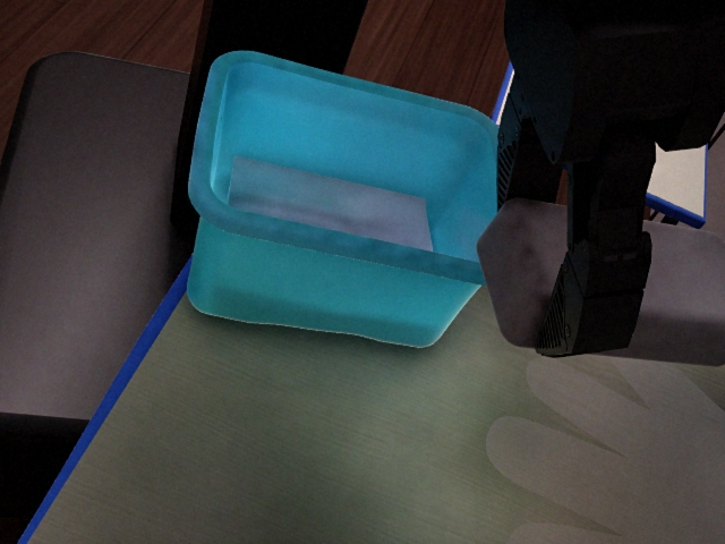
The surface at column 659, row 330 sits 0.417 m from the camera.
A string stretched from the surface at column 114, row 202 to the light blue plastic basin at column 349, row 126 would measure 0.601 m.
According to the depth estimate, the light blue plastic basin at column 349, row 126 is 0.579 m from the camera.
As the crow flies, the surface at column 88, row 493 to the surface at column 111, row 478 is 0.014 m.
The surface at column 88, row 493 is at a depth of 0.450 m.
